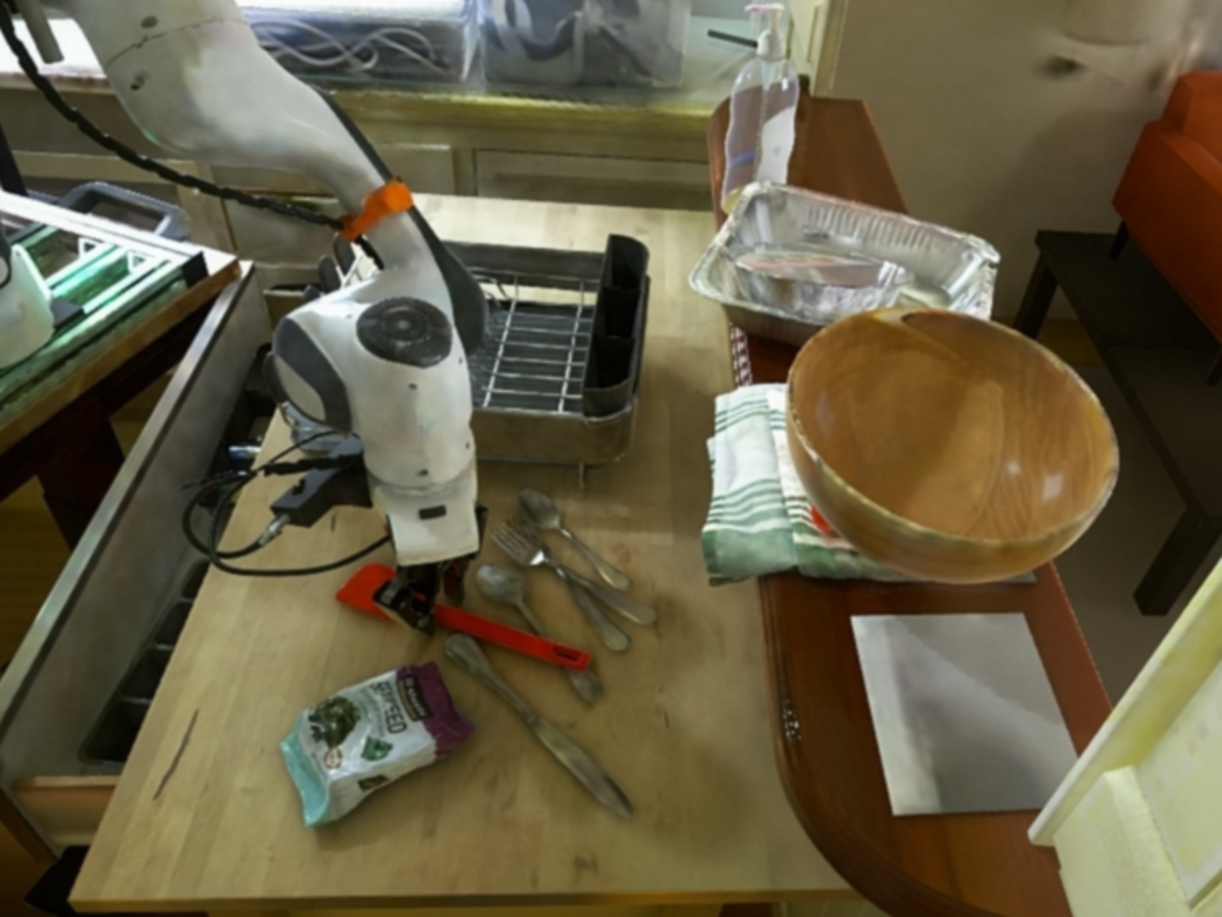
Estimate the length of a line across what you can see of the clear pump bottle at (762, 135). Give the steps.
True size ≈ 8.7 cm
Edges: (728, 131), (793, 140)
Size in the image = sqrt((793 - 728)^2 + (140 - 131)^2) = 66 px
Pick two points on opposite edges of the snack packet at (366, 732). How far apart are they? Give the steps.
True size ≈ 8.8 cm
Edges: (342, 690), (393, 780)
Size in the image = sqrt((393 - 342)^2 + (780 - 690)^2) = 103 px
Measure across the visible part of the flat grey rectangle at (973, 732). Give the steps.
True size ≈ 16.2 cm
Edges: (948, 615), (990, 810)
Size in the image = sqrt((990 - 948)^2 + (810 - 615)^2) = 199 px
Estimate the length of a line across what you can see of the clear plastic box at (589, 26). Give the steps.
True size ≈ 39.4 cm
Edges: (479, 20), (686, 33)
Size in the image = sqrt((686 - 479)^2 + (33 - 20)^2) = 207 px
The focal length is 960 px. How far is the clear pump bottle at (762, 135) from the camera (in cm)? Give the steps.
Depth = focal length * true size / size in the image = 960 * 8.7 / 66 = 126.5 cm
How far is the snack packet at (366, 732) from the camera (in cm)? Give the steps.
Depth = focal length * true size / size in the image = 960 * 8.8 / 103 = 82.0 cm
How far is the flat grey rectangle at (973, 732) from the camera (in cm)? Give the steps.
Depth = focal length * true size / size in the image = 960 * 16.2 / 199 = 78.2 cm
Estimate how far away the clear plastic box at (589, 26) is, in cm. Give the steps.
Depth = focal length * true size / size in the image = 960 * 39.4 / 207 = 182.7 cm
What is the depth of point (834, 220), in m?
1.197
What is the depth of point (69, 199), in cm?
136.0
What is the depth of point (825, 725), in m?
0.723
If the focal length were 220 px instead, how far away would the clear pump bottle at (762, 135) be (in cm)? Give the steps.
Depth = focal length * true size / size in the image = 220 * 8.7 / 66 = 29.0 cm
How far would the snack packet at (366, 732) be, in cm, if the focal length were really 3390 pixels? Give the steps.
Depth = focal length * true size / size in the image = 3390 * 8.8 / 103 = 289.6 cm
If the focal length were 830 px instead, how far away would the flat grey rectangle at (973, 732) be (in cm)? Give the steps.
Depth = focal length * true size / size in the image = 830 * 16.2 / 199 = 67.6 cm
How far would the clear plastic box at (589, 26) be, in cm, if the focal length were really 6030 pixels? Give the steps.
Depth = focal length * true size / size in the image = 6030 * 39.4 / 207 = 1147.7 cm
